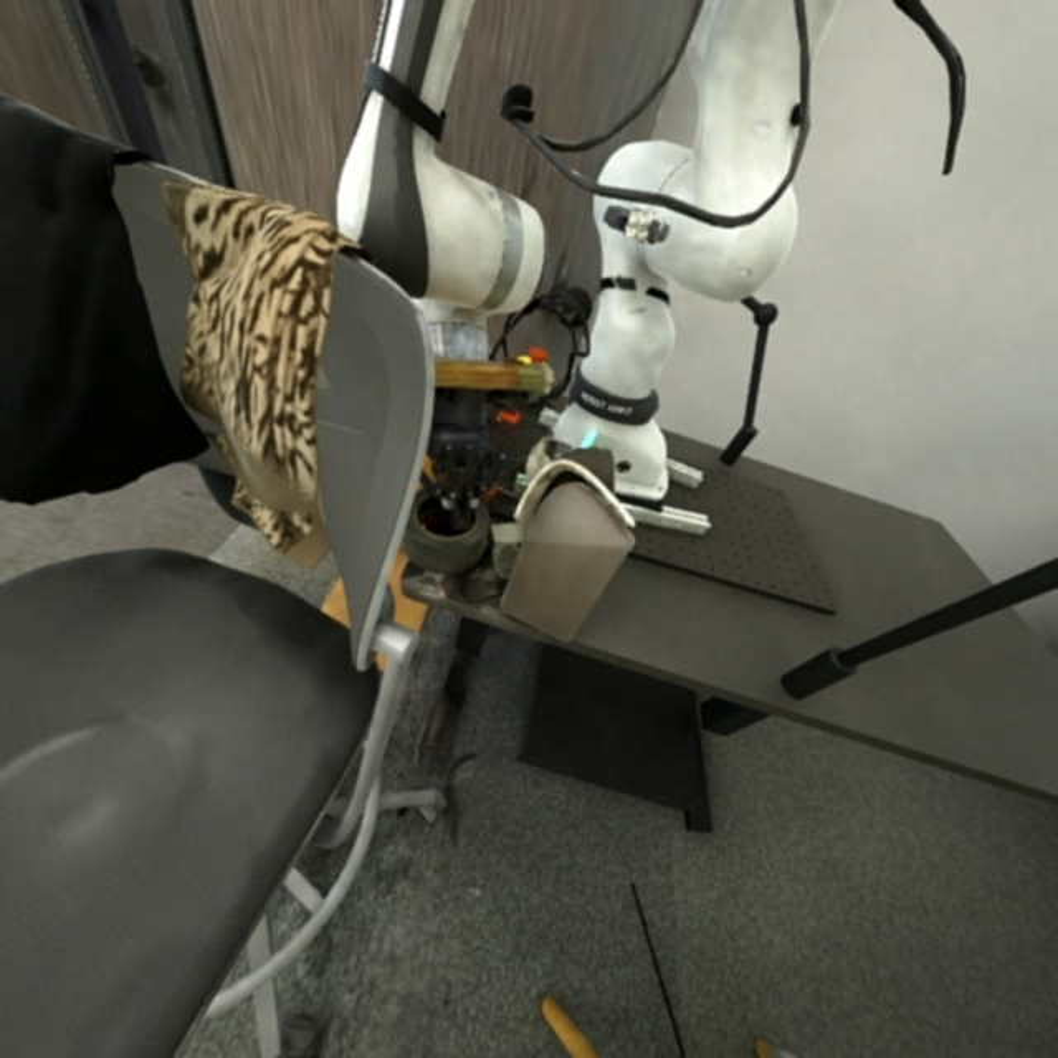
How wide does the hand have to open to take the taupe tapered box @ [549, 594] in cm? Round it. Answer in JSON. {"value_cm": 10}
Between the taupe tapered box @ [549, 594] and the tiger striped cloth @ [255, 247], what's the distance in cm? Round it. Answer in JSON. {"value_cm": 36}
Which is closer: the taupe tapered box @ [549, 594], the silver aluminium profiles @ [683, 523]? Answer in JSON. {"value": "taupe tapered box"}
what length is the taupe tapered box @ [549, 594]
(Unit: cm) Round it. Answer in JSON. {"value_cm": 22}
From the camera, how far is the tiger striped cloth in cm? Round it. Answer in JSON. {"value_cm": 24}
